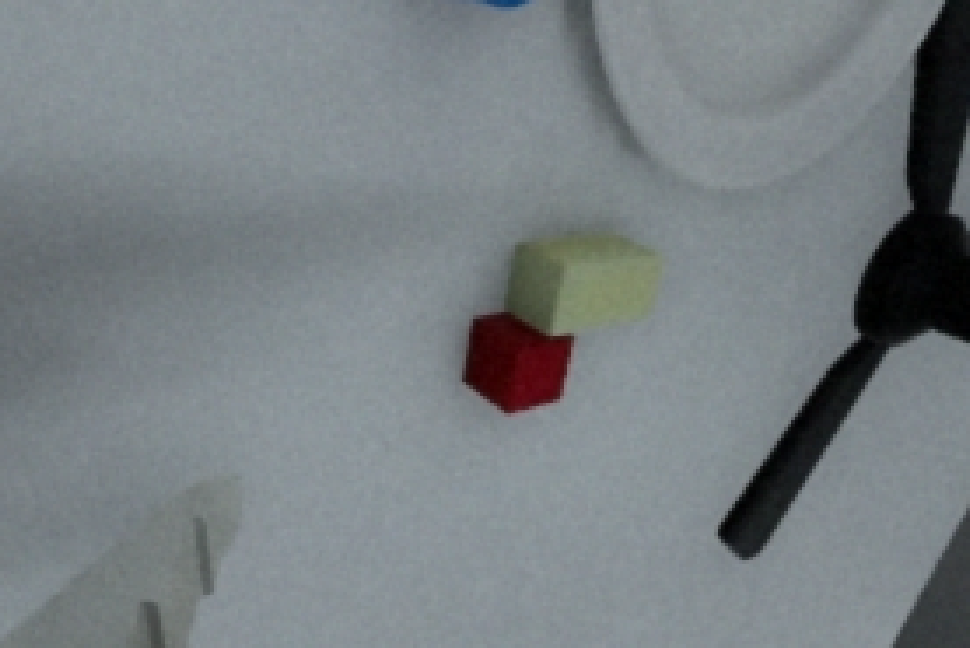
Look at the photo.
(1) I'm curious how wide the red cube seen at (x=541, y=373) is. In cm, please.
Solution: 2.8
(2) Work out how long the pale yellow block seen at (x=618, y=267) is. In cm, please.
Solution: 4.3
(3) From this vantage point, how far off is the red cube seen at (x=541, y=373)? In cm, please.
Solution: 22.9
(4) So how far is the white dish seen at (x=768, y=22) from the red cube seen at (x=541, y=373)? In cm, please.
Solution: 12.5
